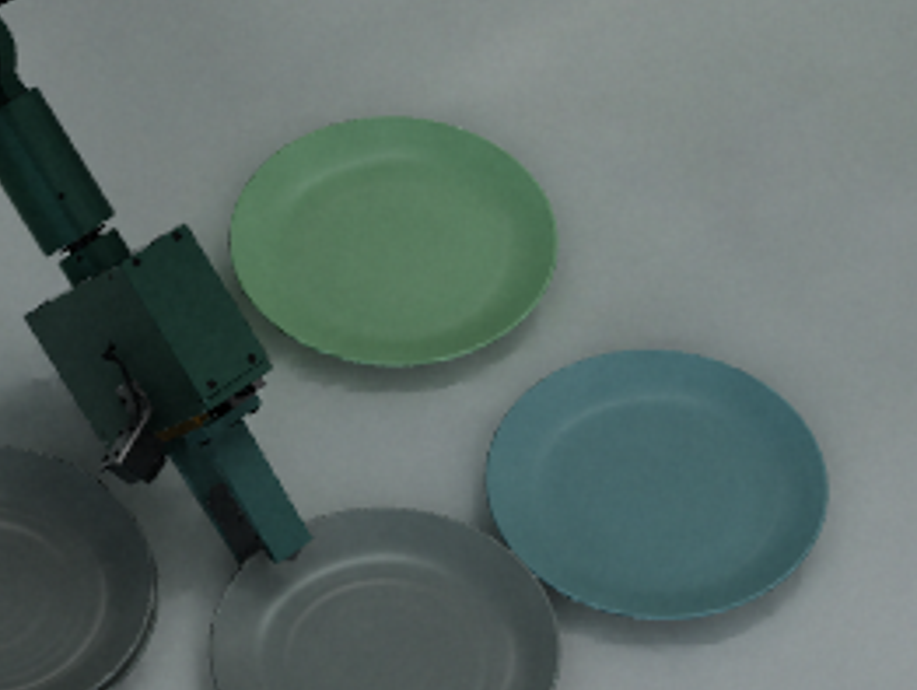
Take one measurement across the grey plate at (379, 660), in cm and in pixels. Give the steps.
Physical size ≈ 18.1 cm
Edges: (210, 649), (560, 649)
Size in pixels = 560 - 210 = 350 px
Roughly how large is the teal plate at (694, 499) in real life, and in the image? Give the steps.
Physical size ≈ 18.3 cm
Edges: (486, 485), (828, 485)
Size in pixels = 828 - 486 = 342 px
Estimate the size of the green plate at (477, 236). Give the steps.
Physical size ≈ 18.5 cm
Edges: (227, 241), (560, 241)
Size in pixels = 560 - 227 = 333 px
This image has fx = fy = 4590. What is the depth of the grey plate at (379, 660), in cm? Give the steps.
Depth = focal length × physical size / size in pixels = 4590 × 18.1 / 350 = 237.4 cm
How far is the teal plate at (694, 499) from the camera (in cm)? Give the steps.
Depth = focal length × physical size / size in pixels = 4590 × 18.3 / 342 = 245.6 cm
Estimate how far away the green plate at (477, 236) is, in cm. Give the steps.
Depth = focal length × physical size / size in pixels = 4590 × 18.5 / 333 = 255.0 cm
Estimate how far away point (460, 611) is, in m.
2.416
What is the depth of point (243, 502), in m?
2.387
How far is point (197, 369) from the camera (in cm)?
233.1
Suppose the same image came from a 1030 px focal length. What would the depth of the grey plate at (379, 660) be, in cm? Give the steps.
Depth = focal length × physical size / size in pixels = 1030 × 18.1 / 350 = 53.3 cm
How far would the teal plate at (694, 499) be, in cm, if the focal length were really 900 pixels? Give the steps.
Depth = focal length × physical size / size in pixels = 900 × 18.3 / 342 = 48.2 cm
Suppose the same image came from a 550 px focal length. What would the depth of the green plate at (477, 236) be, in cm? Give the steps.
Depth = focal length × physical size / size in pixels = 550 × 18.5 / 333 = 30.6 cm
